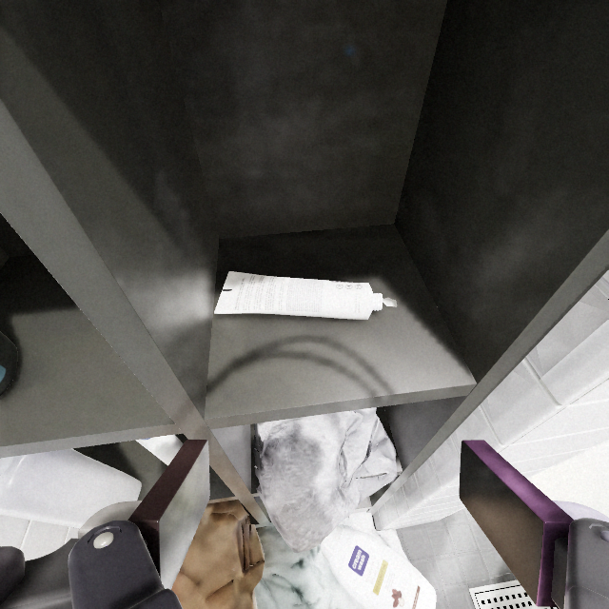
What is the distance between the grey cloth seen at [324, 478] and the tube seen at [252, 297], measured point to point? Tell me briefly.
It's about 8.4 inches.
What is the distance between pixel [515, 216] and pixel [515, 476], measured point to point? Tell me briefly.
It's about 5.7 inches.
What is the distance between pixel [425, 479] and pixel [109, 129], measured point to point? Tell me briefly.
It's about 18.0 inches.
What is the distance between pixel [417, 505] and pixel [112, 433], measured point to point? Tell me briefly.
It's about 16.5 inches.
What is the range offset of the grey cloth seen at [324, 478] behind pixel [109, 129]? Tell me briefly.
I'd say 8.5 inches.
